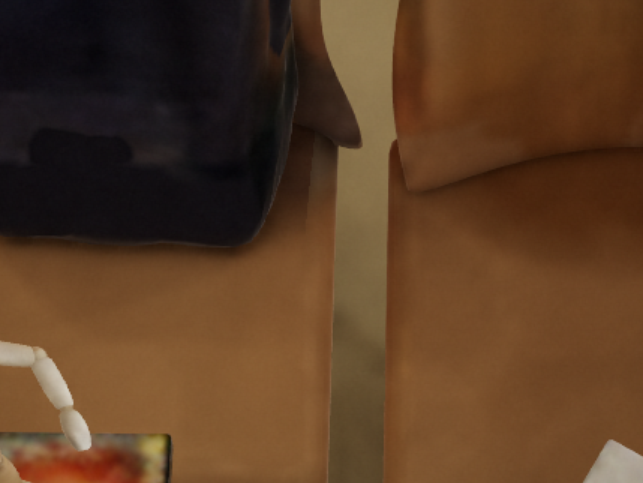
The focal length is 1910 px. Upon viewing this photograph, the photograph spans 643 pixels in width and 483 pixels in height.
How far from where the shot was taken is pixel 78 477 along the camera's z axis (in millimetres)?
1397

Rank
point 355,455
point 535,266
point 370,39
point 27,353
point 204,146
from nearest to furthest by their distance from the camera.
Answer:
point 27,353 → point 204,146 → point 535,266 → point 355,455 → point 370,39

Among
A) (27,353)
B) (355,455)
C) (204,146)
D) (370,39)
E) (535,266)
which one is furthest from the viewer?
(370,39)

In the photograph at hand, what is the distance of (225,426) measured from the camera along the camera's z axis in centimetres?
178.9

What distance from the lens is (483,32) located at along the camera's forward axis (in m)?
1.757

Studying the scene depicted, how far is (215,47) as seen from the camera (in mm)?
1652

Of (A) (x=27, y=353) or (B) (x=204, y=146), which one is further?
(B) (x=204, y=146)

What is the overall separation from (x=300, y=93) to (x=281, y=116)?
10.6 centimetres

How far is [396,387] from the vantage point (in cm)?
181.0

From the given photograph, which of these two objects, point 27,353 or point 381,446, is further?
point 381,446

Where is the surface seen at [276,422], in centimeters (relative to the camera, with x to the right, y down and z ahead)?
(-4.2, 17.0, 179.1)

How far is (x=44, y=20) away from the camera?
165.1 cm

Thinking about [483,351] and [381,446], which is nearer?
[483,351]

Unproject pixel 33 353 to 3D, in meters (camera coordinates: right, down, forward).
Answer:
(-0.176, 0.068, 1.163)

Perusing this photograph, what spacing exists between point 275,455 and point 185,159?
0.287 m

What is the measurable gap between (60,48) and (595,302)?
571 millimetres

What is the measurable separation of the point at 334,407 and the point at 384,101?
17.13 inches

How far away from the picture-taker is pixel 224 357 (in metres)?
1.823

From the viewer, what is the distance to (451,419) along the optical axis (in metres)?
1.788

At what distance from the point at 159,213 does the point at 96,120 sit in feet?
0.468

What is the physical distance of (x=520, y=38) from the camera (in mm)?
1781

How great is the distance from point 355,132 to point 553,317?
27.7 centimetres

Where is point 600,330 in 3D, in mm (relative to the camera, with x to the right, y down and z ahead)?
(268, 86, 1829)
